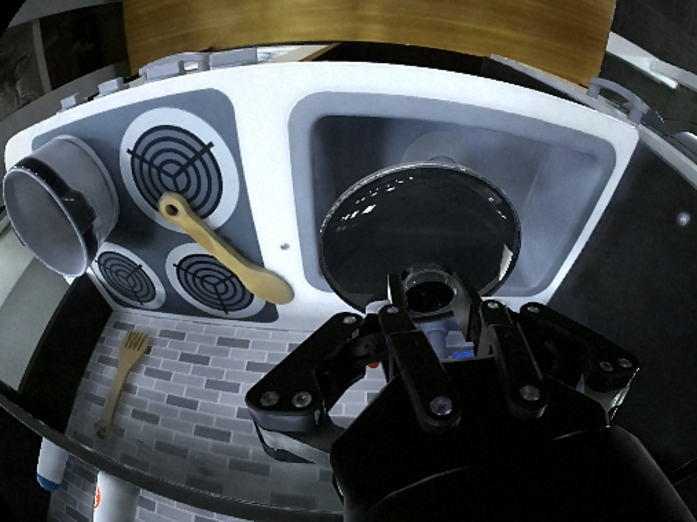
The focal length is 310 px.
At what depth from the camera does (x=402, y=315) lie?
0.118 m

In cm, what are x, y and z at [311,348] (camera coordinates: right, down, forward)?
(-1.3, 3.0, 10.2)

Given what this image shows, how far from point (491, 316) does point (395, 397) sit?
0.183ft

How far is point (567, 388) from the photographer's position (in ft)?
0.235

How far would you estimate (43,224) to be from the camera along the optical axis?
0.215m

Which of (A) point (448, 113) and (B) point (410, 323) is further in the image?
(A) point (448, 113)

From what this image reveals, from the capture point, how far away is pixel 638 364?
2.67 inches

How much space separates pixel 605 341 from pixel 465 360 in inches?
2.26

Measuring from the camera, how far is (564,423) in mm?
60

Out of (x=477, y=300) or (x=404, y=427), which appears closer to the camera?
(x=404, y=427)

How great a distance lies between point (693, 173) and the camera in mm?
109

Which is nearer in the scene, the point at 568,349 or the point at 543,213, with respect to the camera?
the point at 568,349

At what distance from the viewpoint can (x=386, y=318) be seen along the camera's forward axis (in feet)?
0.383

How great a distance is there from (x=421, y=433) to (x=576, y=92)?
1.227 feet

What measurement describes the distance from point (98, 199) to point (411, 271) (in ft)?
0.856

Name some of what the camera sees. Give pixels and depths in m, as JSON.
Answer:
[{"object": "grey pot", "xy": [58, 193], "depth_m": 0.158}, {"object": "wooden utensil", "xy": [136, 346], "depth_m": 0.318}, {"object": "wooden spoon", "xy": [253, 279], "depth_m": 0.283}]

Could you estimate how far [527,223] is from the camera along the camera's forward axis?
0.973 ft

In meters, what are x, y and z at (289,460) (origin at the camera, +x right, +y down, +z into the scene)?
(-0.021, 0.063, 0.083)
